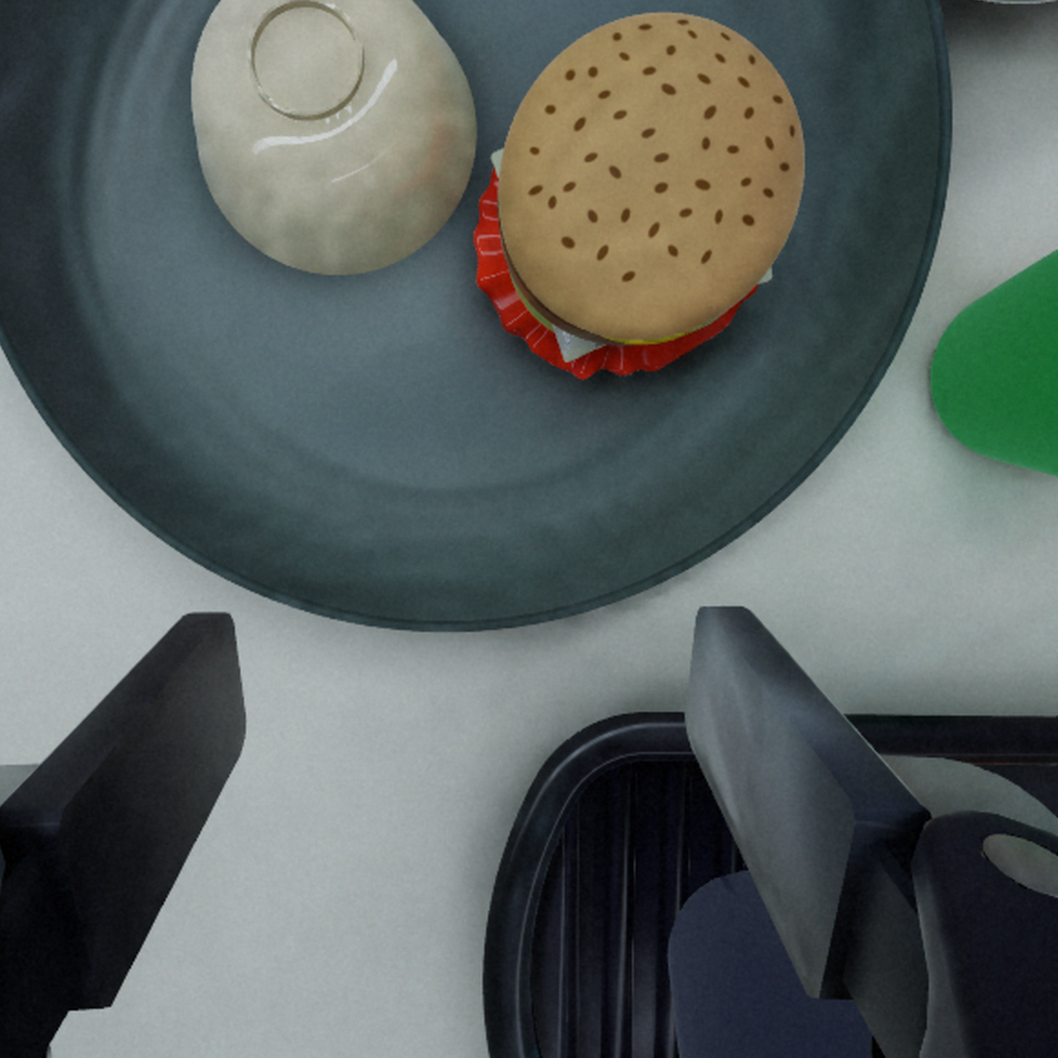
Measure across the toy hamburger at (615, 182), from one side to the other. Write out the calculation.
True size ~ 6.4 cm
Edge pixels: (511, 123), (771, 270)
Size in pixels = sqrt((771 - 511)**2 + (270 - 123)**2) = 299 px
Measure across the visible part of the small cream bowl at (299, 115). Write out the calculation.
True size ~ 7.5 cm
Edge pixels: (215, 200), (438, 32)
Size in pixels = sqrt((438 - 215)**2 + (200 - 32)**2) = 279 px
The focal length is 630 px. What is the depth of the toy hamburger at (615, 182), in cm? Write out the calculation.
Distance = focal length * true size / size in pixels = 630 * 6.4 / 299 = 13.5 cm
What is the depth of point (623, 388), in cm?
19.1
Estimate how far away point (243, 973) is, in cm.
20.6
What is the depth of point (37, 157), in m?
0.175
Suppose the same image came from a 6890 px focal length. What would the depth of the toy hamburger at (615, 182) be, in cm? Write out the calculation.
Distance = focal length * true size / size in pixels = 6890 * 6.4 / 299 = 147.5 cm
